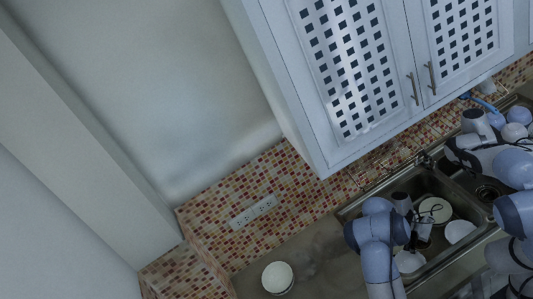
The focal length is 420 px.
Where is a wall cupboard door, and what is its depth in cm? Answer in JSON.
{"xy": [332, 54], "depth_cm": 128.6}
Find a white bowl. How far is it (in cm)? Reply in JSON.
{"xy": [275, 279], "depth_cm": 197.5}
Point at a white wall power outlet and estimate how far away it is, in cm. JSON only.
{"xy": [265, 203], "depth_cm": 192.9}
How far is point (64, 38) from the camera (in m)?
1.30
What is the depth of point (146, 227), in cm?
151.7
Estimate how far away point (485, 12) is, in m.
1.42
